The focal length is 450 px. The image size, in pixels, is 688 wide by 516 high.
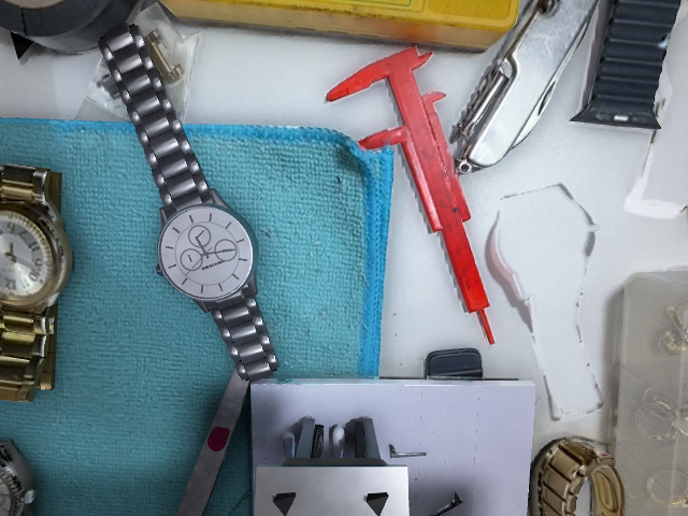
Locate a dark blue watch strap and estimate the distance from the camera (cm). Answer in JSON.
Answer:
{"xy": [612, 89], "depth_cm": 17.2}

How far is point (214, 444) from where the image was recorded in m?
0.191

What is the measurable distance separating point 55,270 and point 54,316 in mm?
28

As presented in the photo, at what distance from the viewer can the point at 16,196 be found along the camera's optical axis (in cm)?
16.9

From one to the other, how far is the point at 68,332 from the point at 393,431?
0.142 meters

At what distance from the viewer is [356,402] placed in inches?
7.35

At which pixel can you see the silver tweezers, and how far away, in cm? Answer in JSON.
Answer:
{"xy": [229, 407], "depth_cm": 19.0}

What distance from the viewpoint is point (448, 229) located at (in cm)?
18.2

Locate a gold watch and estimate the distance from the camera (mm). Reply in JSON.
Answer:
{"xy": [559, 493], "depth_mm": 185}

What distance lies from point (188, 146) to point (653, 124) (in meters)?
0.179

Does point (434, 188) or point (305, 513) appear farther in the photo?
point (434, 188)

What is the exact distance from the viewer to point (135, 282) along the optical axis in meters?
0.185

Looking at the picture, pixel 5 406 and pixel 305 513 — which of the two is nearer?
pixel 305 513

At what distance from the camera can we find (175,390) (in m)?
0.194

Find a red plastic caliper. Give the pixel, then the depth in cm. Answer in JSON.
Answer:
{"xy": [445, 202], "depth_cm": 18.1}

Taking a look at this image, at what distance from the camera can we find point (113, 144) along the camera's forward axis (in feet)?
0.577

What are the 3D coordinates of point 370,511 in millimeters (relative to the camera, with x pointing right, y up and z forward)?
(5, -44, 79)

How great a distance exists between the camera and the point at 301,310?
18.6cm

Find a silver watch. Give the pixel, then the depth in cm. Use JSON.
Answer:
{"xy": [192, 229], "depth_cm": 17.3}

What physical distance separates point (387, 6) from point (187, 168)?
0.092 meters

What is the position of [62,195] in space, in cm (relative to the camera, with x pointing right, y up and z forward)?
(-11.1, 2.5, 18.0)

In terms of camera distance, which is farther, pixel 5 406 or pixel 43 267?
pixel 5 406

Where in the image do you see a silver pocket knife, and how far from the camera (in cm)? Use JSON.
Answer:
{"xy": [528, 49], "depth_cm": 16.3}
